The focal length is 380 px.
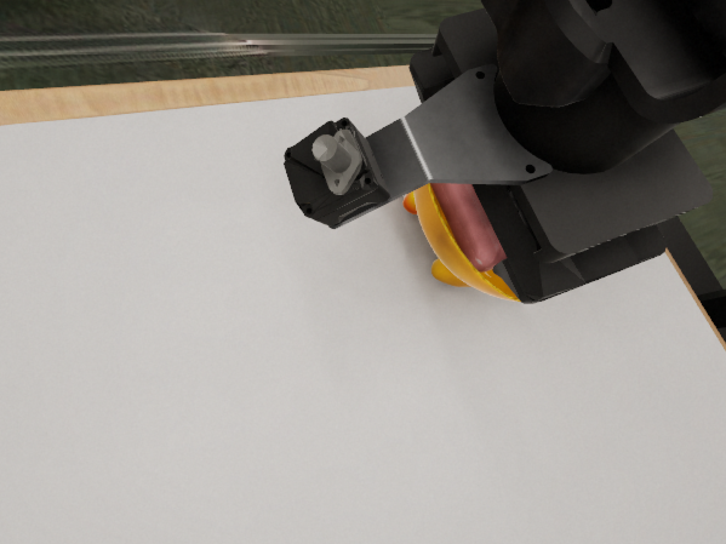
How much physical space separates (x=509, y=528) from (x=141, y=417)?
0.21 metres

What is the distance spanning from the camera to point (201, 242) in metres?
0.23

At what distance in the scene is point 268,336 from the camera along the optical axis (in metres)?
0.22

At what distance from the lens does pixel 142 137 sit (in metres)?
0.23

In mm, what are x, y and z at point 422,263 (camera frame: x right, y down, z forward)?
(42, -7, 271)

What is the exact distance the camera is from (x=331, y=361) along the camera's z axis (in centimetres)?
23.1

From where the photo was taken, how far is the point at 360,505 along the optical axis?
21.4 centimetres

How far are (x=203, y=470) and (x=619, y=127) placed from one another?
0.22m

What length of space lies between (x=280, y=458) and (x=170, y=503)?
0.174ft

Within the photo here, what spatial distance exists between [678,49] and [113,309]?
0.25m

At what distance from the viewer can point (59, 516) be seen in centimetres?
17.4

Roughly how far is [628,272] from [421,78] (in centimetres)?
27.0

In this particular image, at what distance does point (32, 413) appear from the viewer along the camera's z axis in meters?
0.18

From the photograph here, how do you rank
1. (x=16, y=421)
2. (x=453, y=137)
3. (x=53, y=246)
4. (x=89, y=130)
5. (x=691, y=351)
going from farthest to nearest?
(x=691, y=351) > (x=89, y=130) > (x=53, y=246) > (x=16, y=421) > (x=453, y=137)

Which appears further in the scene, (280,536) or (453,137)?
(280,536)

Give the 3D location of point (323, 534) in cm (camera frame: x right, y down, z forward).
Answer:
(-2.0, 13.2, 20.4)

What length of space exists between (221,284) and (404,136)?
0.15 metres

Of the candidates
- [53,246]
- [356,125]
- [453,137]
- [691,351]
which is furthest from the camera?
[691,351]

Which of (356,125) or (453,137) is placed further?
(356,125)

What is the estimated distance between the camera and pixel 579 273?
146mm

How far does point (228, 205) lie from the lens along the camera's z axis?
239 mm

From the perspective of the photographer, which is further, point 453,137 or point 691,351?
point 691,351

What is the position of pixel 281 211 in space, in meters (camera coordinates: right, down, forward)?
(-0.053, -0.041, 0.249)
